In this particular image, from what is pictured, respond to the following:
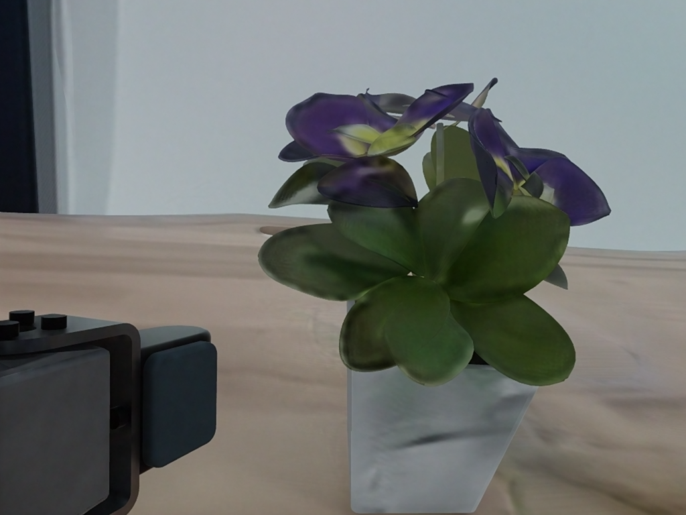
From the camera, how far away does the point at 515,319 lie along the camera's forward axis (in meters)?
0.15

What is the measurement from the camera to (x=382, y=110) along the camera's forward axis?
17.9 cm

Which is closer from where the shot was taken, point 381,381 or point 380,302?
point 380,302

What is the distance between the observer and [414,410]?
0.550 feet

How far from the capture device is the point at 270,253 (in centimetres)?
14.9

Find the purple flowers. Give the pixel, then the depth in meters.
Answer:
[503, 232], 0.145 meters

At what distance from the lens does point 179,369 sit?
0.335 ft

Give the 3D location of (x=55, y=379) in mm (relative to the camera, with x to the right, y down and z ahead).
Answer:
(-44, 18, 80)

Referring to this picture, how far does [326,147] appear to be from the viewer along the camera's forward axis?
156 millimetres

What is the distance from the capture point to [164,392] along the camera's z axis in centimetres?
9.9

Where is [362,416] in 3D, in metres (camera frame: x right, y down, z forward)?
(0.006, 0.050, 0.167)

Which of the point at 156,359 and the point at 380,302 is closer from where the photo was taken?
the point at 156,359

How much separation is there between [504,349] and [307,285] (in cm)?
5.7

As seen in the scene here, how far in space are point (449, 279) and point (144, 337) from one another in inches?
3.17

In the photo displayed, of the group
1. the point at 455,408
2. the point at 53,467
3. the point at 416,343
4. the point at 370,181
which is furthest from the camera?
the point at 455,408

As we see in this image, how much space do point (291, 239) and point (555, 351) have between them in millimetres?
79

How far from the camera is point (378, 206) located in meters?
0.14
